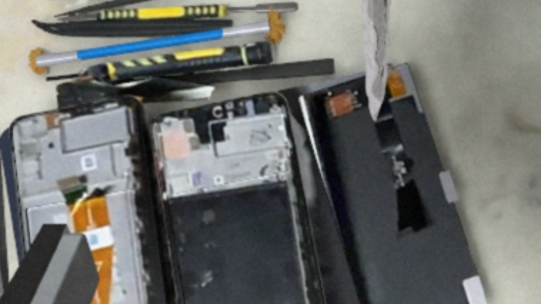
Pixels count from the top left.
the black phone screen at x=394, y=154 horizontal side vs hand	right
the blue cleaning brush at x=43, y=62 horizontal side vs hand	left
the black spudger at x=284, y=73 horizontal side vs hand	left
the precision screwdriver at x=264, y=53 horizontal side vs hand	left
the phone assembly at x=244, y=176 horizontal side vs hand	left
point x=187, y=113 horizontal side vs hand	left
